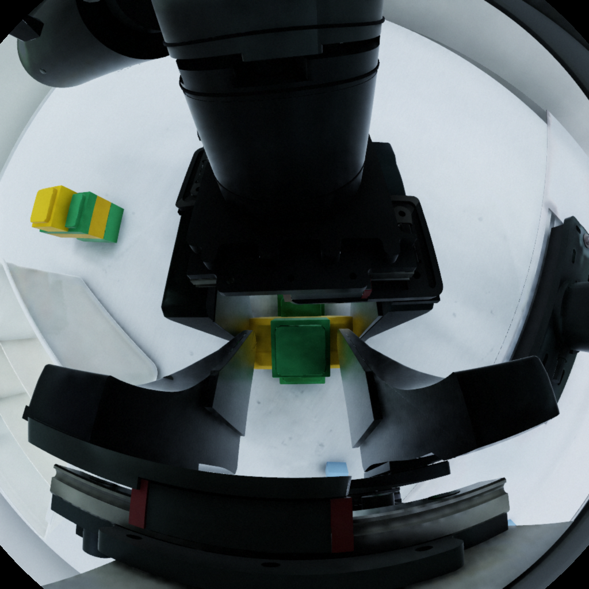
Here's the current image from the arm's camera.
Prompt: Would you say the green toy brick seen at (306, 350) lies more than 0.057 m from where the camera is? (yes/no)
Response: Yes

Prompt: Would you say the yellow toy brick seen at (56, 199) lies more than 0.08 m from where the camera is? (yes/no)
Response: Yes

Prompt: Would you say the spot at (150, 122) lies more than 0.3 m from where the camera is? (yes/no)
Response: No

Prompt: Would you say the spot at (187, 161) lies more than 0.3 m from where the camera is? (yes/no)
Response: No

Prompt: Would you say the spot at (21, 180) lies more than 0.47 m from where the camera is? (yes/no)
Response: No

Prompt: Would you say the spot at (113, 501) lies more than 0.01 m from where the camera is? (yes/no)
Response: Yes

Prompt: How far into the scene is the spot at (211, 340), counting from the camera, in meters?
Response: 0.192 m

